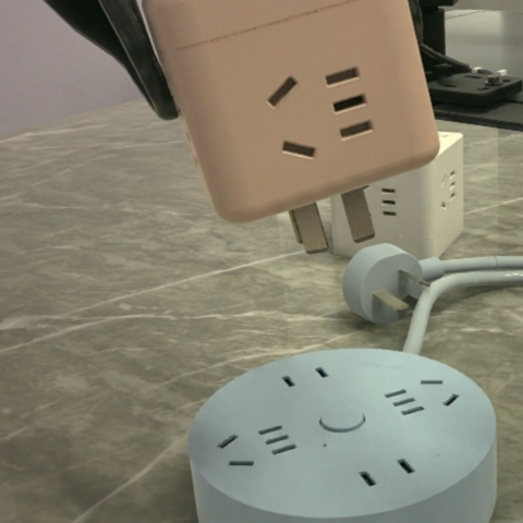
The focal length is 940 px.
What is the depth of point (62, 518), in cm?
31.5
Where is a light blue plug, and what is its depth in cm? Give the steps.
Pixel: (390, 296)
Edges: (379, 324), (400, 249)
Apparent size = sqrt((400 - 379)^2 + (324 - 249)^2) = 78 px
Real size ≈ 3.6 cm
Depth = focal length * real size / apparent size = 940 * 3.6 / 78 = 43.4 cm
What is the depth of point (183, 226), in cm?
57.8
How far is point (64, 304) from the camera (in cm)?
47.7
